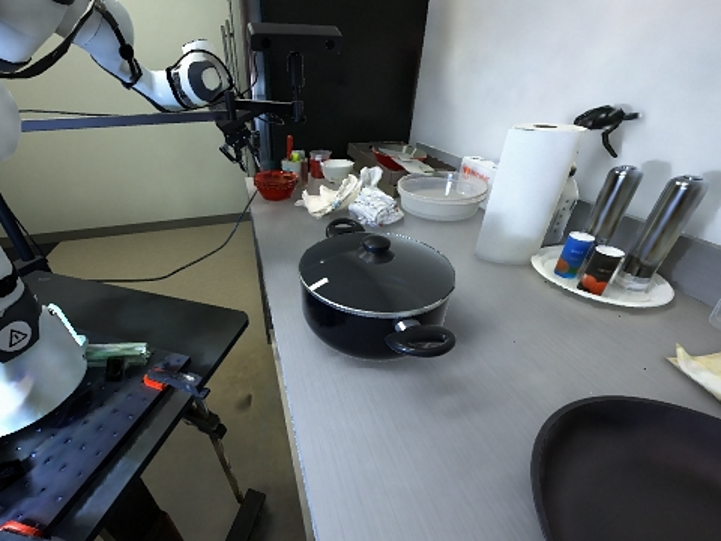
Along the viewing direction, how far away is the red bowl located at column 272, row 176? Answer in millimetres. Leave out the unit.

1137

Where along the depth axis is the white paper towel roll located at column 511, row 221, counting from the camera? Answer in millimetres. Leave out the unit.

735

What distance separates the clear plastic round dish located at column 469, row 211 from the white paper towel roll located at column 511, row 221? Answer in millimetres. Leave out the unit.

253

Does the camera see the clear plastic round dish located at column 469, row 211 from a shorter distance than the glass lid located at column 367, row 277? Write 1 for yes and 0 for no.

0

